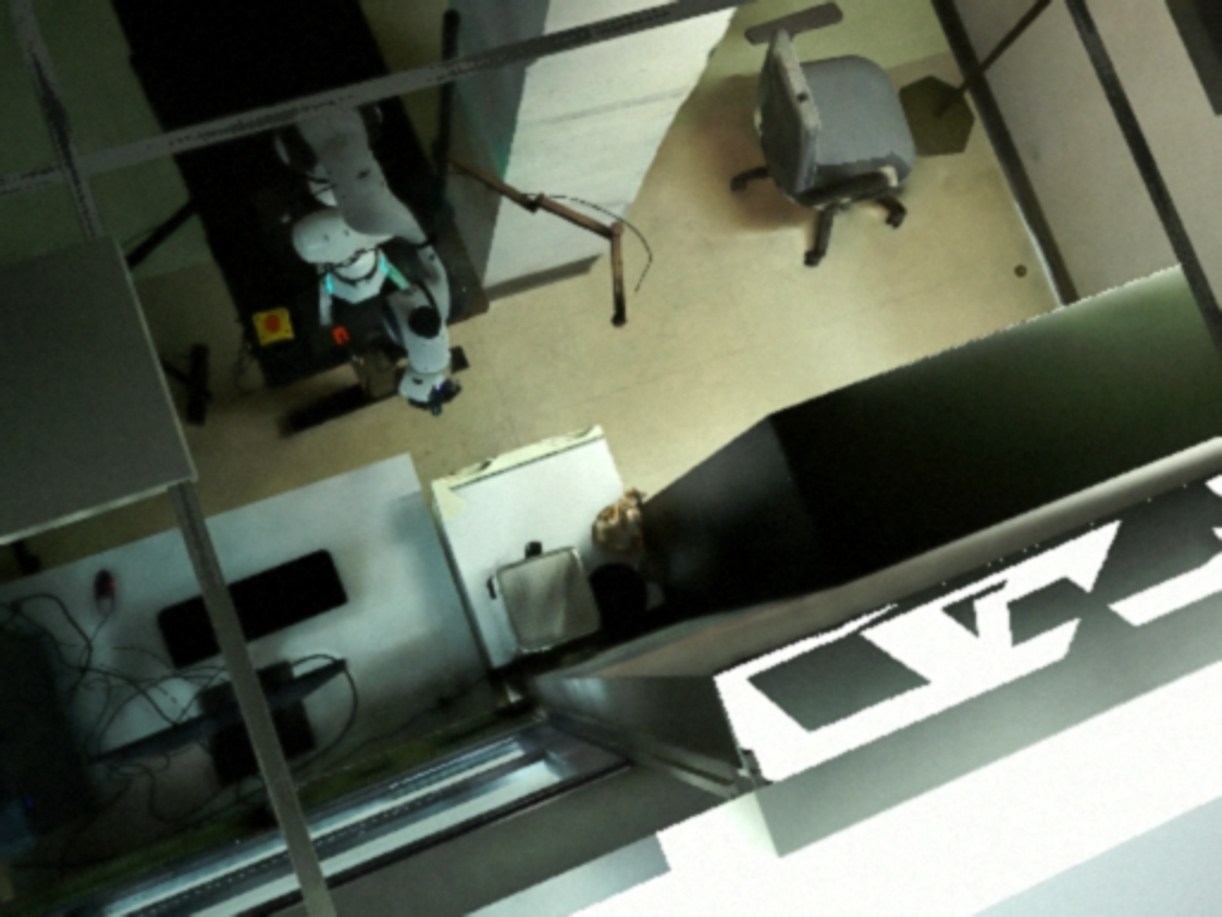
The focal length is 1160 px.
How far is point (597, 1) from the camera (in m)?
2.330
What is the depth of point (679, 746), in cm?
146.4
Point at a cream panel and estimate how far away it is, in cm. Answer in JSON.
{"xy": [492, 466], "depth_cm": 304.6}
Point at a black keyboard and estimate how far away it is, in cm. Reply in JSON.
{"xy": [256, 605], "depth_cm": 298.6}
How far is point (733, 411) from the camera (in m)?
4.072
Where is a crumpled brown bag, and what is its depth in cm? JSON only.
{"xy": [626, 524], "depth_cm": 301.4}
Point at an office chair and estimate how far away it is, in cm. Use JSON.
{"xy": [831, 103], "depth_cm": 376.4}
